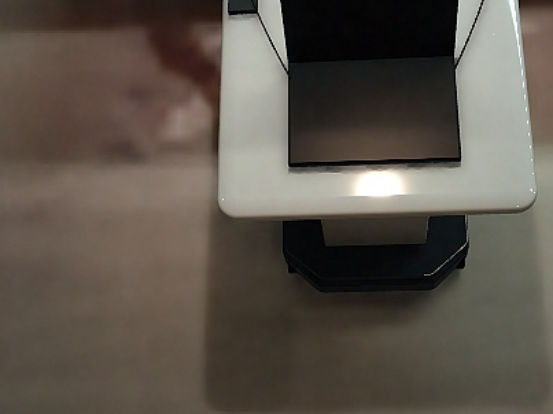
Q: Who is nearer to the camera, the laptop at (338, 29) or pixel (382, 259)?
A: laptop at (338, 29)
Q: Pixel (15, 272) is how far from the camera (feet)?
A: 9.6
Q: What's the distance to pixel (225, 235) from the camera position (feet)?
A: 9.6
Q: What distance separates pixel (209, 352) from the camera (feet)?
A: 9.2
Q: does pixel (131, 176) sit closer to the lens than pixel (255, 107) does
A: No
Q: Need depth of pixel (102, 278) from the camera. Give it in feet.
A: 9.5
